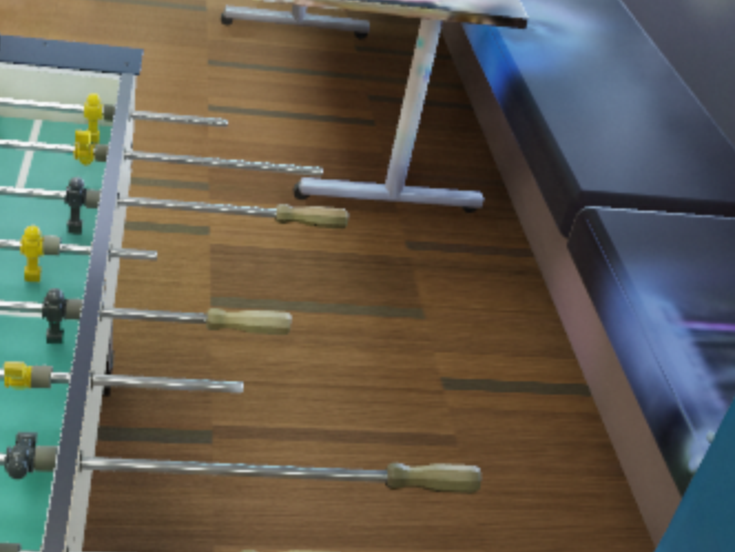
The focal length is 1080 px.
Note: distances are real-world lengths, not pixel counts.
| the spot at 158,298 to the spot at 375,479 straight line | 1.62 metres |
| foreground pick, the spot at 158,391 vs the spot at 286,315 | The spot at 286,315 |
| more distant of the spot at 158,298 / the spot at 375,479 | The spot at 158,298 |
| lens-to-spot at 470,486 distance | 1.44 metres |
